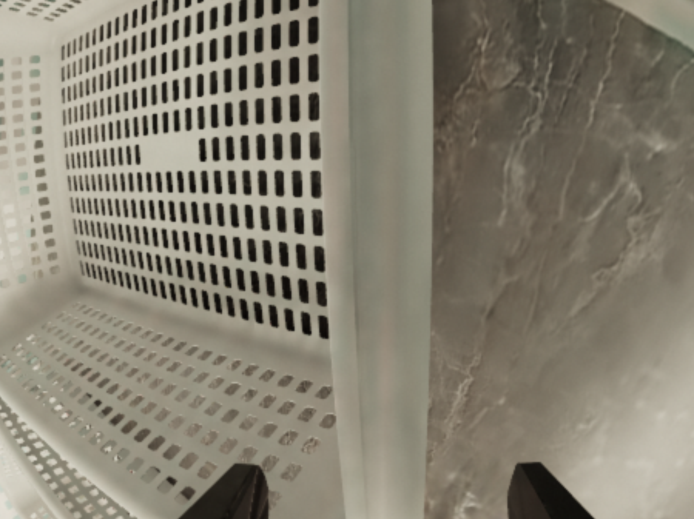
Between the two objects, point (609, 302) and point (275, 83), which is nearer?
point (609, 302)

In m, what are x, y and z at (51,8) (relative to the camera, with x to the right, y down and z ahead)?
(-0.195, -0.161, 0.229)

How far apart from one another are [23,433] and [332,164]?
40.3 centimetres

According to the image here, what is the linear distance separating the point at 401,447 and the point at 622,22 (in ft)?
0.476

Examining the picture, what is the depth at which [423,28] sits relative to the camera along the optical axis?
0.061m

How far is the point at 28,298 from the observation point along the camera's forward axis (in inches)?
11.55

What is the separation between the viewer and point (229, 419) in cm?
27.8

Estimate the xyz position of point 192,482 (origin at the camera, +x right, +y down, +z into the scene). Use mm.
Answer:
(-61, 85, 158)

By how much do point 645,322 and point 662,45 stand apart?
0.098m

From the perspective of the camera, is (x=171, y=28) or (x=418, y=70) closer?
(x=418, y=70)

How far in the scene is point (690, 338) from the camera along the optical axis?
0.440 feet

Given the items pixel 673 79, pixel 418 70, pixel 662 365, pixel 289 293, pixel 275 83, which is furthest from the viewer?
pixel 289 293

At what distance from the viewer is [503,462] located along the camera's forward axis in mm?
187

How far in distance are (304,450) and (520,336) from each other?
14.6 cm

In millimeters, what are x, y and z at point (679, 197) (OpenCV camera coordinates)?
(110, -21, 126)

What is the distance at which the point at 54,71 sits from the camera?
0.276m

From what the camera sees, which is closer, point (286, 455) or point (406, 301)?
point (406, 301)

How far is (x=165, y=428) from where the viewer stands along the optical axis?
0.185 m

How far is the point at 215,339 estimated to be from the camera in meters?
0.242

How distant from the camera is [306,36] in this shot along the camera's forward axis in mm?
173

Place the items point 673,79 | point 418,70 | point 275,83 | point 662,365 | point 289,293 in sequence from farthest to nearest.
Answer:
point 289,293 > point 275,83 > point 662,365 > point 673,79 > point 418,70

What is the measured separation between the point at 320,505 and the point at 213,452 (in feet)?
0.174

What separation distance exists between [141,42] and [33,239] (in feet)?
0.561
